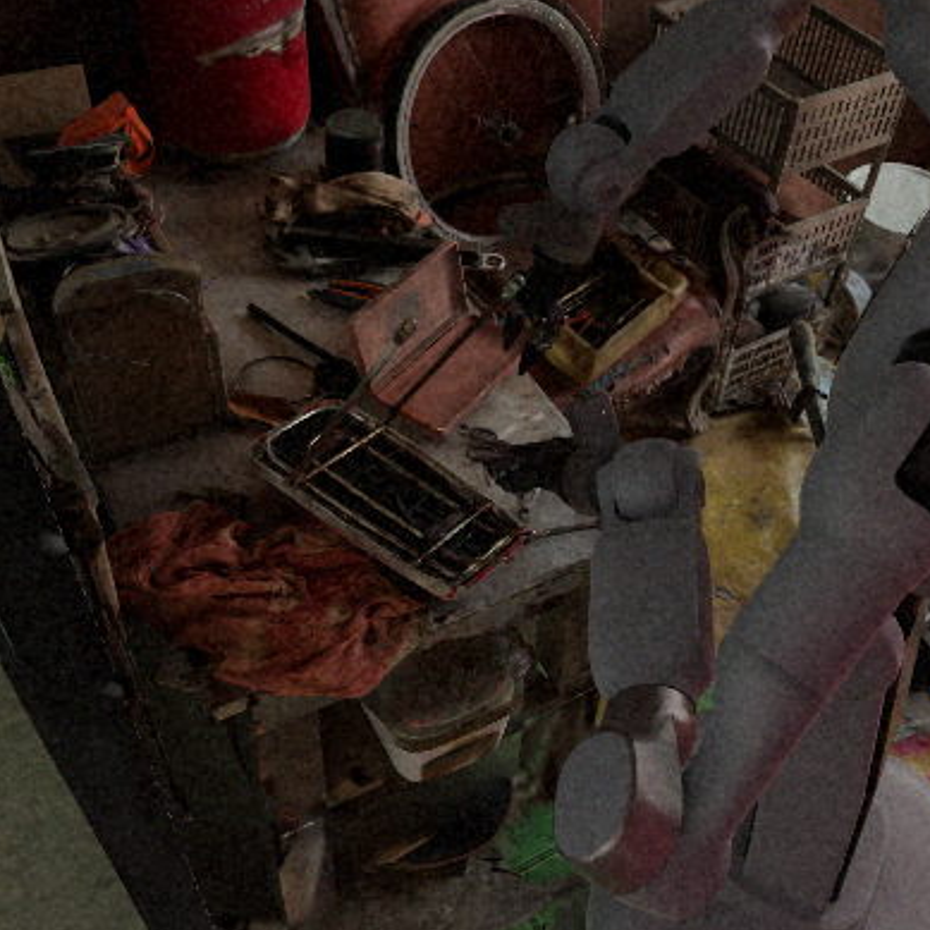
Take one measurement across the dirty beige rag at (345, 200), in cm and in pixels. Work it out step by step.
True span: about 24.3 cm
Edge pixels: (265, 194), (420, 206)
Span in the image = sqrt((420 - 265)^2 + (206 - 194)^2) = 155 px
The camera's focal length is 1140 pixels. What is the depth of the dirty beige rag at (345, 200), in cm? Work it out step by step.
Distance from the camera = focal length * true span / span in the image = 1140 * 24.3 / 155 = 178.7 cm
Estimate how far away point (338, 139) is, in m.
1.86
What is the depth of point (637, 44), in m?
2.55
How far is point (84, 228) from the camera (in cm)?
148.8
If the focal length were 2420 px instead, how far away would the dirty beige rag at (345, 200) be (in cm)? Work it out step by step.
Distance from the camera = focal length * true span / span in the image = 2420 * 24.3 / 155 = 379.4 cm
